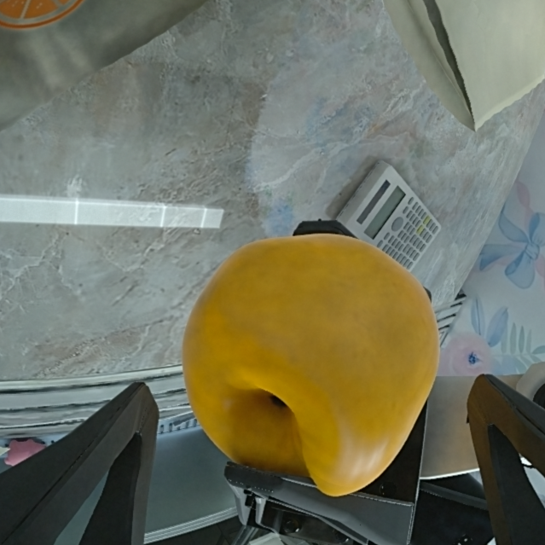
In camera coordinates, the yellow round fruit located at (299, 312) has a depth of 75mm.
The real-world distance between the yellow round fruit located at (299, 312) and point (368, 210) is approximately 295mm.
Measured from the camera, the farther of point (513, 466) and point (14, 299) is point (14, 299).
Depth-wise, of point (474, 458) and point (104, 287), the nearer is point (474, 458).
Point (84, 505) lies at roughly 444mm from the camera.
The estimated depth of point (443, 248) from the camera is 509mm.
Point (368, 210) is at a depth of 348mm.
